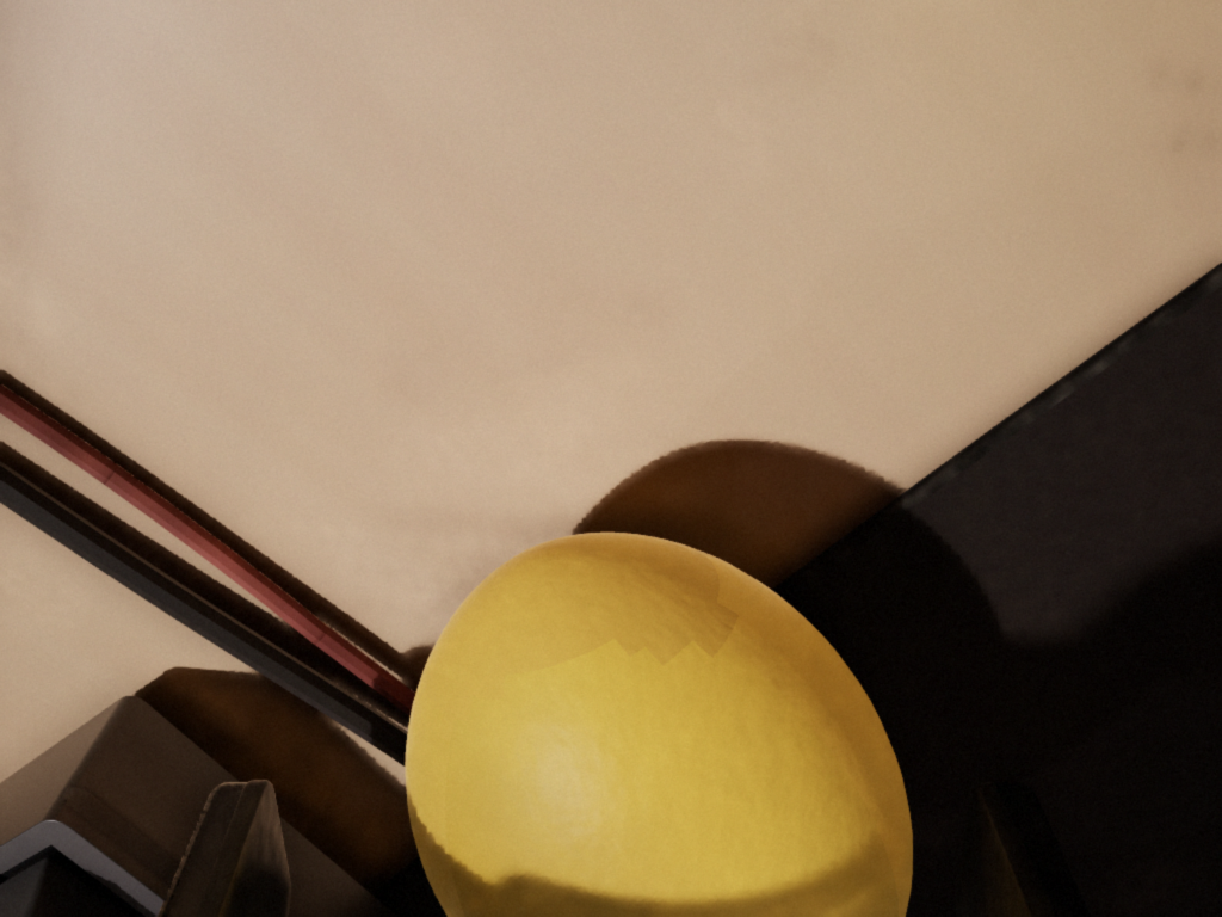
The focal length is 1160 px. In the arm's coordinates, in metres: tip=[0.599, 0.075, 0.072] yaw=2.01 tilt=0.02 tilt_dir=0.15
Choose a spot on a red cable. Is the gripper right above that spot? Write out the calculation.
Red cable: pixel (255, 589)
Spot straight below the gripper: (622, 714)
Error right in the image ≈ -0.049 m
Error up in the image ≈ 0.022 m
Image right, in the arm's axes = (cos(yaw), sin(yaw)) = (cos(2.01), sin(2.01)) = (-0.425, 0.905)
Image up, in the arm's axes = (-sin(yaw), cos(yaw)) = (-0.905, -0.425)
Move = error right * image right + error up * image up = -0.049 * (-0.425, 0.905) + 0.022 * (-0.905, -0.425) = (0.001, -0.054) m
Goal = tip + move = (0.599, 0.075) + (0.001, -0.054) = (0.600, 0.021) m
Distance to move = sqrt(0.001^2 + (-0.054)^2) = 0.054 m
Lined up (within 0.02 m)? 0.054 >= 0.02, so no
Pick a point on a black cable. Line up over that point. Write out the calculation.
Black cable: pixel (123, 561)
Spot straight below the gripper: (622, 714)
Error right in the image ≈ -0.067 m
Error up in the image ≈ 0.027 m
Image right, in the arm's axes = (cos(yaw), sin(yaw)) = (cos(2.01), sin(2.01)) = (-0.425, 0.905)
Image up, in the arm's axes = (-sin(yaw), cos(yaw)) = (-0.905, -0.425)
Move = error right * image right + error up * image up = -0.067 * (-0.425, 0.905) + 0.027 * (-0.905, -0.425) = (0.004, -0.072) m
Goal = tip + move = (0.599, 0.075) + (0.004, -0.072) = (0.603, 0.003) m
Distance to move = sqrt(0.004^2 + (-0.072)^2) = 0.072 m
Already lined up (within 0.02 m)? 0.072 >= 0.02, so no
